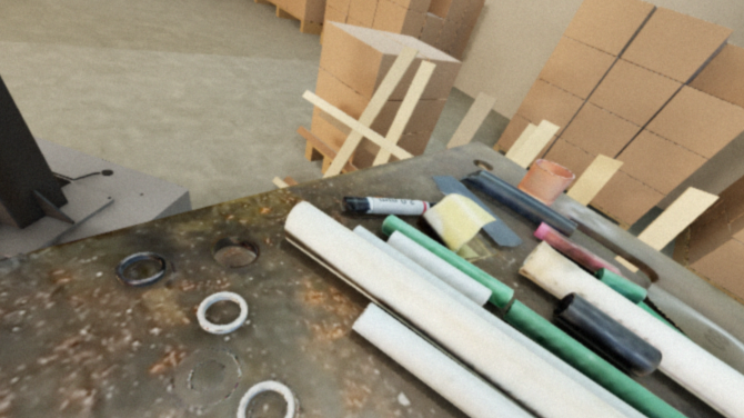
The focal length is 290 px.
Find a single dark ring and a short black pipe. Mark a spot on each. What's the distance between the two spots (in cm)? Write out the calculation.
Single dark ring: at (136, 282), depth: about 17.2 cm
Short black pipe: at (641, 365), depth: about 22.3 cm
Gap in the image plane: about 35.2 cm
Depth gap = 22.3 - 17.2 = 5.1 cm
Distance = sqrt(gap in the image plane^2 + depth gap^2) = sqrt(35.2^2 + 5.1^2) = 35.6 cm
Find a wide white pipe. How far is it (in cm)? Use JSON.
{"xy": [704, 368], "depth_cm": 22.5}
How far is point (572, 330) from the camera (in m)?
0.256
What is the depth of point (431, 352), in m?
0.176
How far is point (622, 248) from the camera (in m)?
0.395
